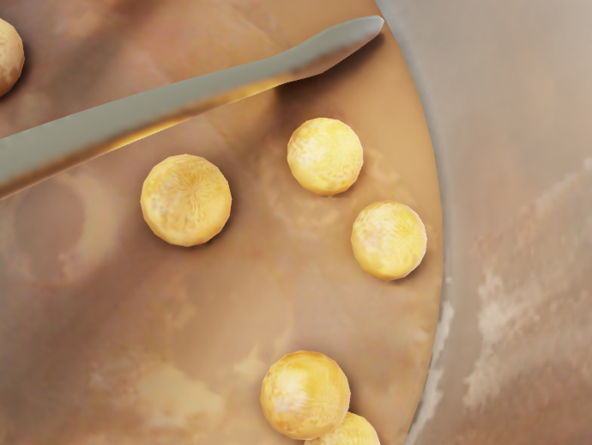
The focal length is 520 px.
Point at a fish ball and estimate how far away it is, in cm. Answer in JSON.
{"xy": [315, 392], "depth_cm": 13.8}
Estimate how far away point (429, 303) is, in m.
0.176
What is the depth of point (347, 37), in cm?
15.4
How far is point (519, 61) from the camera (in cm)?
14.9
